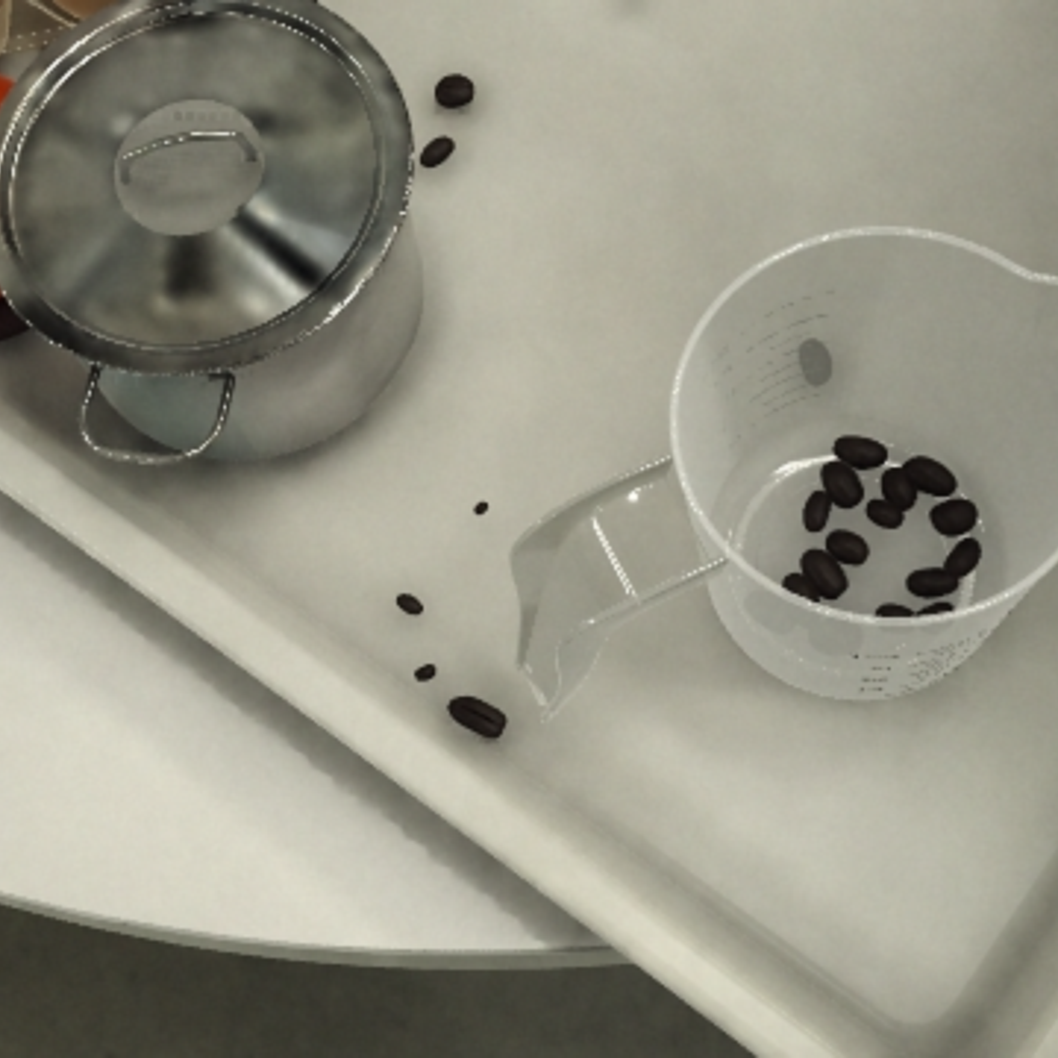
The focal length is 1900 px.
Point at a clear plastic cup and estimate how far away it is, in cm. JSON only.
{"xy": [865, 330], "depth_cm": 41.3}
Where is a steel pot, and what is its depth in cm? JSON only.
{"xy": [236, 409], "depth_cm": 43.9}
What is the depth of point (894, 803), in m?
0.425
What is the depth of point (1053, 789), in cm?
42.2
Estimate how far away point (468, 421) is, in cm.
47.0
